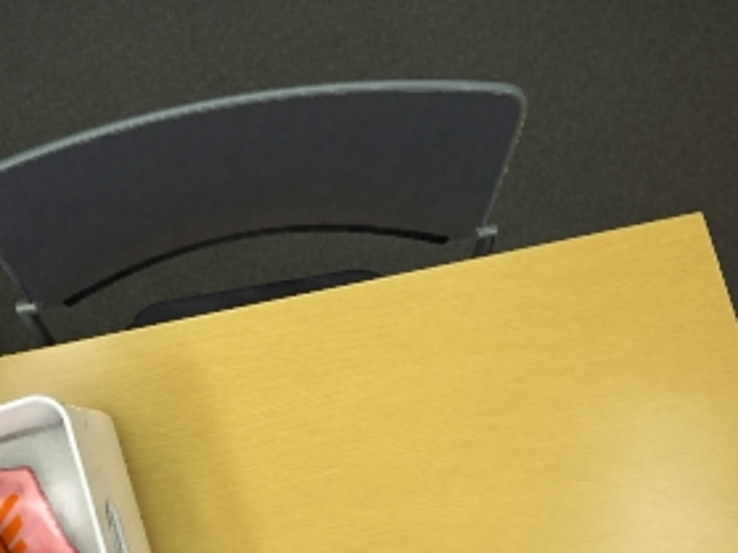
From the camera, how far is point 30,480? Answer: It's roughly 43.6 centimetres from the lens.
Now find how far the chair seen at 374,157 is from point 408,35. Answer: Just about 140.2 centimetres.
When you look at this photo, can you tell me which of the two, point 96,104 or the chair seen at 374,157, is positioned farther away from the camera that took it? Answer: Point 96,104 is the farther one.
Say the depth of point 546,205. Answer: Close to 179.0 centimetres.
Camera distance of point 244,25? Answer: Roughly 174.3 centimetres.
